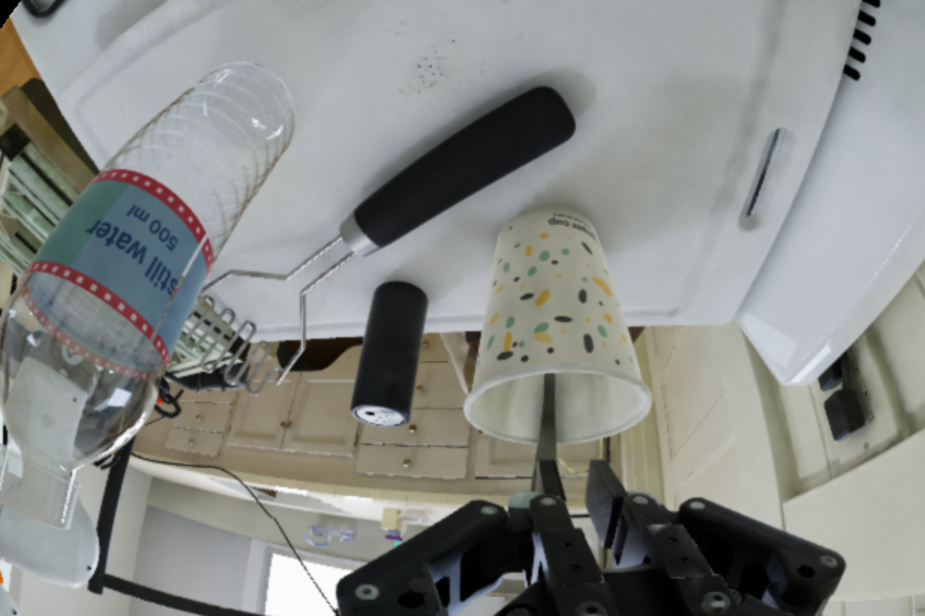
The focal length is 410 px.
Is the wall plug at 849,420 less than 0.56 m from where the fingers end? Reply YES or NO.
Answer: YES
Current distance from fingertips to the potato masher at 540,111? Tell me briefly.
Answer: About 0.156 m straight-line.
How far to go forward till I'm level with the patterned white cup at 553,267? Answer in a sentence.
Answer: I'd say 0.031 m.
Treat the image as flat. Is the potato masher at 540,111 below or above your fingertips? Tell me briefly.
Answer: The potato masher at 540,111 appears above the fingertips in the image.
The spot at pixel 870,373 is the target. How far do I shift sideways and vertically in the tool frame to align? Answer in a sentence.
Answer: To line the gripper up with the spot at pixel 870,373 in its own frame, it should move 0.240 m right and 0.035 m up.
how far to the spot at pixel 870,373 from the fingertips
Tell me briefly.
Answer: Looks like 0.247 m.
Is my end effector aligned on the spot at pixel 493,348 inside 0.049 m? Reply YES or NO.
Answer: NO
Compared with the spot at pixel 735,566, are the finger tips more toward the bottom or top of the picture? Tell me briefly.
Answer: The finger tips are closer to the top edge than the spot at pixel 735,566.
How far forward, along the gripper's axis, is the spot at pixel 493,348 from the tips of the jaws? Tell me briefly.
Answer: Approximately 0.015 m.
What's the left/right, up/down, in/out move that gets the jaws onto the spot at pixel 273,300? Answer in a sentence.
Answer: That's 0.210 m left, 0.079 m up and 0.135 m forward.
